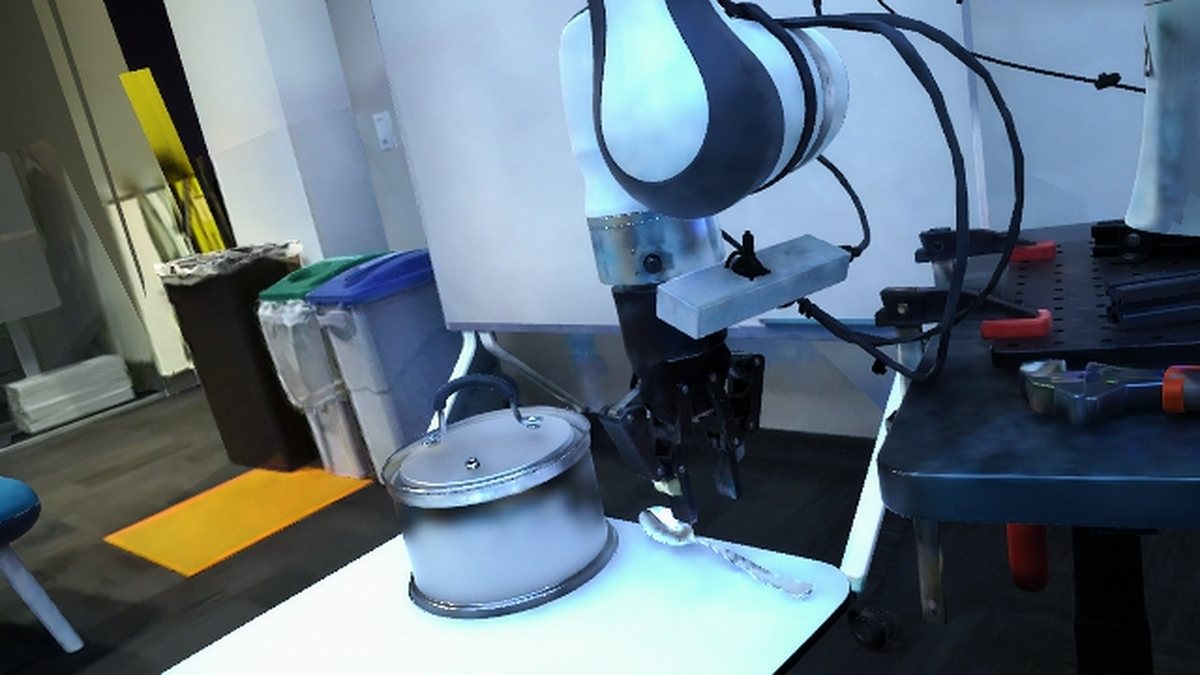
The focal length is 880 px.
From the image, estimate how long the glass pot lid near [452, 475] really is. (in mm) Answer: 160 millimeters
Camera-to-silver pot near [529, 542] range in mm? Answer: 639 millimeters
